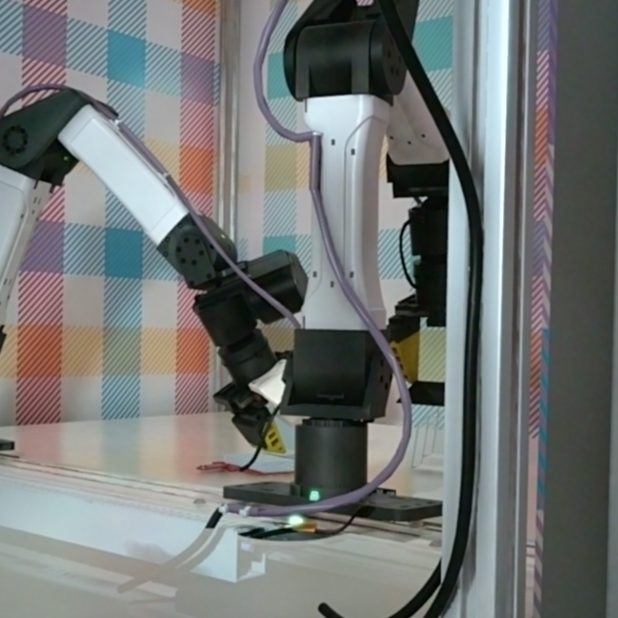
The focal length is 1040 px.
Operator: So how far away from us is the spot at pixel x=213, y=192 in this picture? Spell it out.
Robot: two hundred six centimetres
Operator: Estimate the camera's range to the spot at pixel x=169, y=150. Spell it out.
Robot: one hundred ninety-seven centimetres
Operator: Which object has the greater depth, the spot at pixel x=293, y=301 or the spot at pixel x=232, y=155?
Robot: the spot at pixel x=232, y=155
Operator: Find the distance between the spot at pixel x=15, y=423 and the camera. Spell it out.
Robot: one hundred seventy-one centimetres
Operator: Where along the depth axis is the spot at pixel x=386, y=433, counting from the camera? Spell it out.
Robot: one hundred sixty-two centimetres
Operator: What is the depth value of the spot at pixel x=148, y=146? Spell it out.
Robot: one hundred ninety-three centimetres
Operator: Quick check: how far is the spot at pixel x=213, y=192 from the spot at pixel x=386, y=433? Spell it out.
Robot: sixty-eight centimetres
